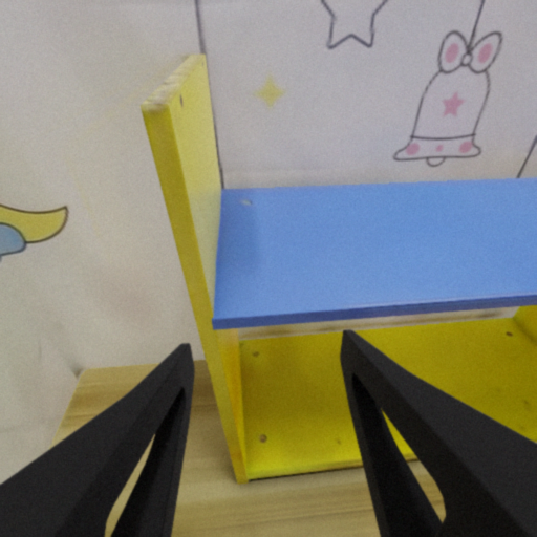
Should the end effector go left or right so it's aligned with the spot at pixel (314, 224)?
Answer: Right for the spot at pixel (314, 224).
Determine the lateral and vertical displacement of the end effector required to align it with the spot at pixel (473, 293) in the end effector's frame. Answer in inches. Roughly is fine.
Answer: Shift 6 inches to the right and 2 inches down.
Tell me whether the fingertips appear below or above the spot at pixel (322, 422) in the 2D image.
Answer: In the 2D image, the fingertips are above the spot at pixel (322, 422).
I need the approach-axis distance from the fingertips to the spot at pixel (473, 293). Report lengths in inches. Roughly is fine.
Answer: Around 5 inches forward.
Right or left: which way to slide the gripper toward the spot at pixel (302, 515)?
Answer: The answer is right.
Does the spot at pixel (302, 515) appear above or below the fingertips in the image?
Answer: The spot at pixel (302, 515) appears below the fingertips in the image.
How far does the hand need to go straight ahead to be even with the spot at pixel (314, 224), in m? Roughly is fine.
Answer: Around 0.21 meters forward.
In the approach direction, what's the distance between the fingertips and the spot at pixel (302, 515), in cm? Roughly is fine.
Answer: That'd be 9 centimeters.
